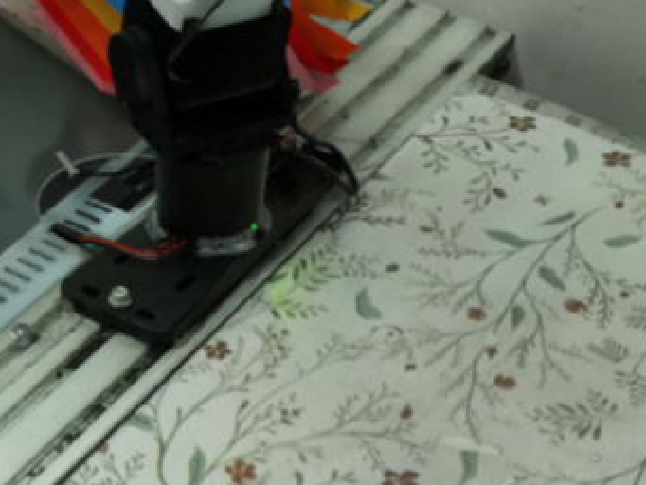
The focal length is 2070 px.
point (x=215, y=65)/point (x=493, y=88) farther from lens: point (x=493, y=88)
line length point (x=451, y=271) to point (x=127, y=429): 22 cm
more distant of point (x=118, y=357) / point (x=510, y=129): point (x=510, y=129)
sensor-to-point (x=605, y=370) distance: 110 cm
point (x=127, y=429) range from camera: 103 cm
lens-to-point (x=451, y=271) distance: 115 cm
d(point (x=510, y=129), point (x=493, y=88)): 5 cm
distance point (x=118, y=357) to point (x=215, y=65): 16 cm
